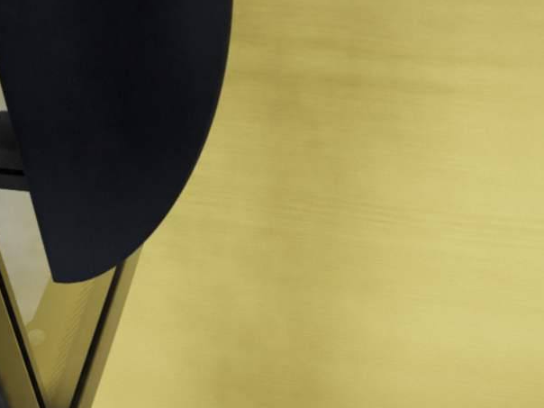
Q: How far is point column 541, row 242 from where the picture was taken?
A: approx. 37.5 cm
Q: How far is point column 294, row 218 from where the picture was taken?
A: approx. 38.4 cm
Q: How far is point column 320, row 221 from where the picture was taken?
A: approx. 38.3 cm
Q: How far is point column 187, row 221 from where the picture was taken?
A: approx. 39.5 cm
